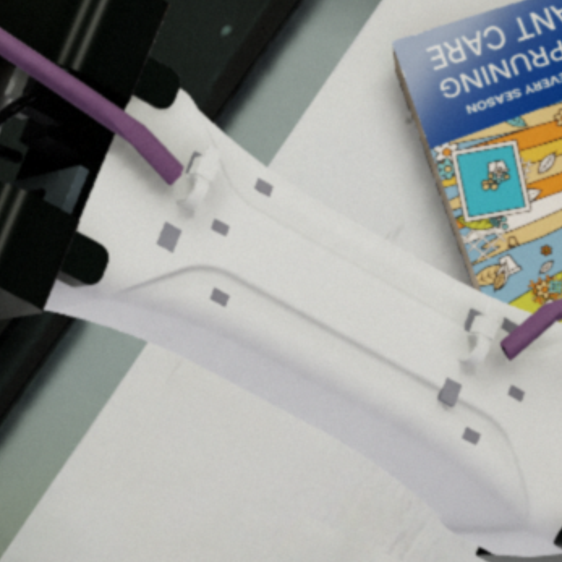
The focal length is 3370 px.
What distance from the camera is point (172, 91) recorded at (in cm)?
88.4

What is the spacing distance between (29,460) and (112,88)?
0.525 meters

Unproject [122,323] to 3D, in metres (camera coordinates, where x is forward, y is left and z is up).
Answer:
(0.908, 0.043, -0.011)

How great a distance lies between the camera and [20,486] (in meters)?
1.376

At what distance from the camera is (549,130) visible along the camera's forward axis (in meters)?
1.301

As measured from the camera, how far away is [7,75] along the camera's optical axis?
935 mm

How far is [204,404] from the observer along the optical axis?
1.305 metres

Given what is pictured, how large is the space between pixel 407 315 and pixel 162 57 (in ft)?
1.485

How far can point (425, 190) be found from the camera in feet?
4.352

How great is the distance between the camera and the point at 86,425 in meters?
1.383

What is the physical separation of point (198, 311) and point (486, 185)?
0.421 m

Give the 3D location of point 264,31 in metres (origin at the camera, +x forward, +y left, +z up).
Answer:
(1.352, 0.007, 0.100)

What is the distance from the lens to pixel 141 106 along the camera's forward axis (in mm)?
881

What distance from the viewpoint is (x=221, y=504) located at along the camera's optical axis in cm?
129.1

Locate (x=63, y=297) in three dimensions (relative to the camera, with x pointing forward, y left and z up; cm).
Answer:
(88.5, 5.7, -0.4)

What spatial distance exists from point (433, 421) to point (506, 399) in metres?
0.023
